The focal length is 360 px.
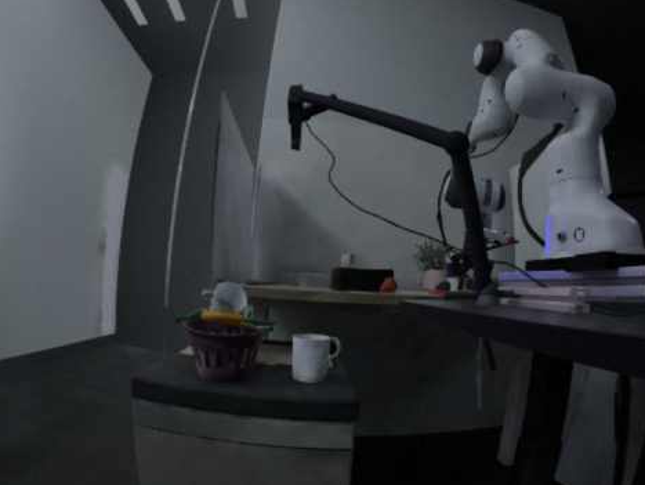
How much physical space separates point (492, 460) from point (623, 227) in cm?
127.2

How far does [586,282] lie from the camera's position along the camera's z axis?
0.453 meters

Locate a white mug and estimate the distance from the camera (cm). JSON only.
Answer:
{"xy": [307, 347], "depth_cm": 63.3}

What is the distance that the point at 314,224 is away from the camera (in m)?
1.667

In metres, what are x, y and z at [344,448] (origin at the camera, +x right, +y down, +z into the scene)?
(0.035, 0.336, 0.519)

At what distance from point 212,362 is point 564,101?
2.624 feet

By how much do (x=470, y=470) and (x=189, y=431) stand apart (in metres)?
1.199

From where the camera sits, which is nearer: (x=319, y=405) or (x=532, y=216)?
(x=319, y=405)

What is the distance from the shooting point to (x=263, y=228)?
165.6 cm

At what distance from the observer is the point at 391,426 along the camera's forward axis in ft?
5.170

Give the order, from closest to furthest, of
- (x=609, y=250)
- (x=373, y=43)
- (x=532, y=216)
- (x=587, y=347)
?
(x=587, y=347) < (x=609, y=250) < (x=532, y=216) < (x=373, y=43)

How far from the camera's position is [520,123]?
1.781 meters

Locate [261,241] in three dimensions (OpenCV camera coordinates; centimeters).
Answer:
(-28.2, -0.6, 164.9)

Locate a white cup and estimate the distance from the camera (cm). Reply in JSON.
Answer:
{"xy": [229, 293], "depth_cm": 76.5}

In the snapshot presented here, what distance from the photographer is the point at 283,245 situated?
5.418 ft

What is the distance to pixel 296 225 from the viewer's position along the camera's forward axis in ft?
5.457

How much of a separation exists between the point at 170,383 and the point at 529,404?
2.242 ft

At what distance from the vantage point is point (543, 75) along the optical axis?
53.3cm

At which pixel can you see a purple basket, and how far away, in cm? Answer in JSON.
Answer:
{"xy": [235, 373], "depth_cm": 59.0}

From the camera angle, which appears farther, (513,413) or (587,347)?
(513,413)
